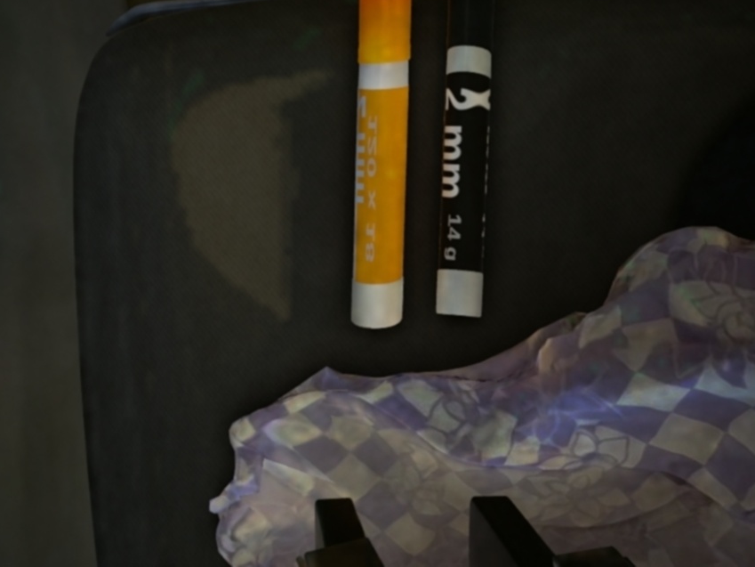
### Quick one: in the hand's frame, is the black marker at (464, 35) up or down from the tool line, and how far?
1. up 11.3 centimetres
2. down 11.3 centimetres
1

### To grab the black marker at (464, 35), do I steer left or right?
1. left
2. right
2

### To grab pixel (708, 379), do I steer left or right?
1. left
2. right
2

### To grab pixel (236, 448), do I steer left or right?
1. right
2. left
2

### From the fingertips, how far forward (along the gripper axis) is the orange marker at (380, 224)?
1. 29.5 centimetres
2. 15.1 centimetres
2

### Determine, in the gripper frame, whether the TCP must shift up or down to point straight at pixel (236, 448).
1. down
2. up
1

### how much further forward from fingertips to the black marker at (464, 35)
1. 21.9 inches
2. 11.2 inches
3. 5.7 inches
3

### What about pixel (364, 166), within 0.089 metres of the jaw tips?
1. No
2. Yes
1

